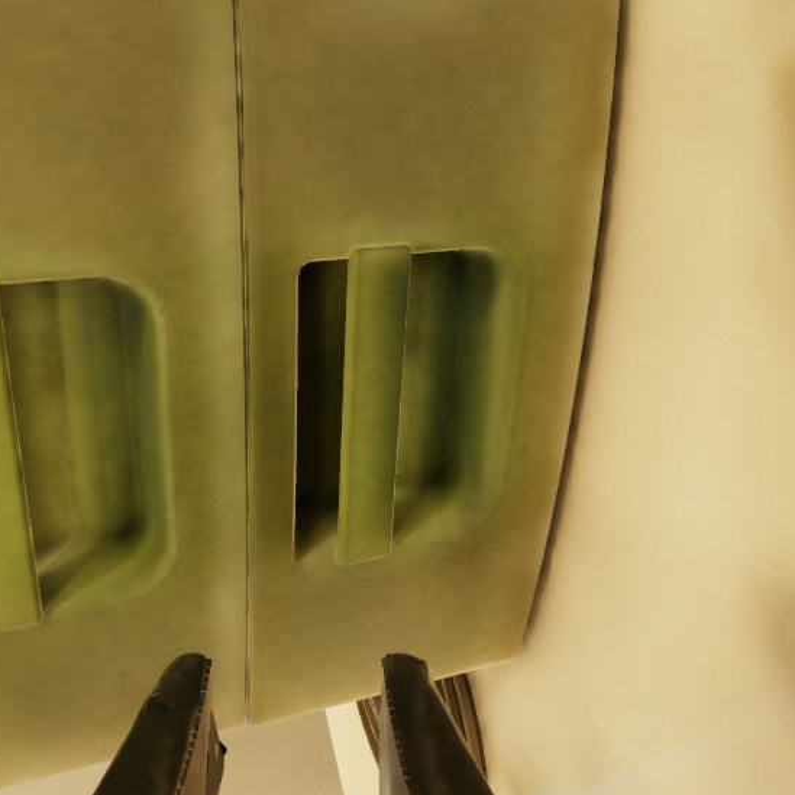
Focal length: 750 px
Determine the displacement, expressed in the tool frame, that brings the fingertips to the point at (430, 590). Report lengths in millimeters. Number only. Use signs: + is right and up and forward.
(26, -37, 50)
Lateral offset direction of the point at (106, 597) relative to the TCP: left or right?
left
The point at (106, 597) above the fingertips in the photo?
yes
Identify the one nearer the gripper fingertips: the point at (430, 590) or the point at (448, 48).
point at (430, 590)
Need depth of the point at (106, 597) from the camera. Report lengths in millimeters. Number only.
130
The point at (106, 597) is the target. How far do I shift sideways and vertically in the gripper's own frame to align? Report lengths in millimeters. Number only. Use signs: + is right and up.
(-34, -20)
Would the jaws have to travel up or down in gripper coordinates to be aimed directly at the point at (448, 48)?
up
